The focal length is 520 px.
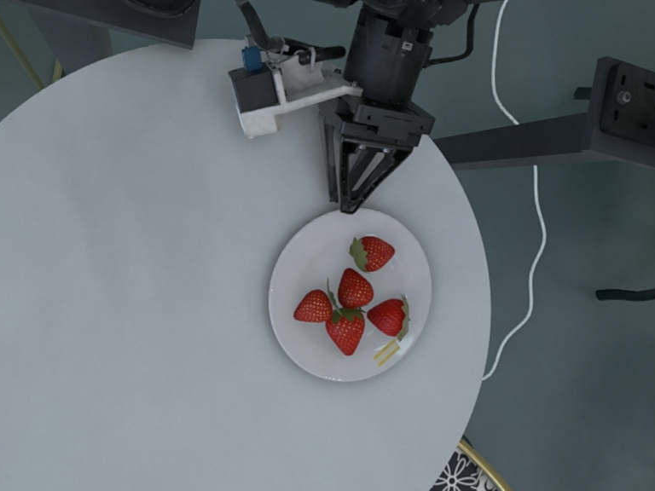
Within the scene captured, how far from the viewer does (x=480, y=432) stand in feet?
4.63

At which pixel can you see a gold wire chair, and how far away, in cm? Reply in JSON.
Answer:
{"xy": [466, 450], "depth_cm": 73.7}

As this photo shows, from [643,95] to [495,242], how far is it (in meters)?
0.85

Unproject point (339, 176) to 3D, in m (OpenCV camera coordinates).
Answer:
(0.010, -0.056, 0.421)

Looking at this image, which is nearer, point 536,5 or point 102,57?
point 102,57

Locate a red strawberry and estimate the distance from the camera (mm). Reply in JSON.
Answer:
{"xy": [385, 315], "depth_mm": 466}

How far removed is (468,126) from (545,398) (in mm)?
780

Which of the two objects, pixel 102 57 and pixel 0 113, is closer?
pixel 102 57

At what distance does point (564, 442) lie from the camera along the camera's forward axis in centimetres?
151.7

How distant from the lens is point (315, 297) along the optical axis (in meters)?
0.44

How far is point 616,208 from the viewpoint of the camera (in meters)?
1.50

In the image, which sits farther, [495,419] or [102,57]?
[495,419]

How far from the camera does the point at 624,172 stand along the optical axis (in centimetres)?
149.5

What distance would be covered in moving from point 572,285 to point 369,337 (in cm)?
116.9

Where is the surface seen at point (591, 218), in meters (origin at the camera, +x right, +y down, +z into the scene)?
(0.723, -0.074, 1.470)

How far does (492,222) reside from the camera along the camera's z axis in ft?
4.46

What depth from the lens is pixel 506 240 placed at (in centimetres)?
137.9

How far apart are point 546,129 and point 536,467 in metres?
1.13

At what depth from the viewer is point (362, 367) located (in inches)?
18.97
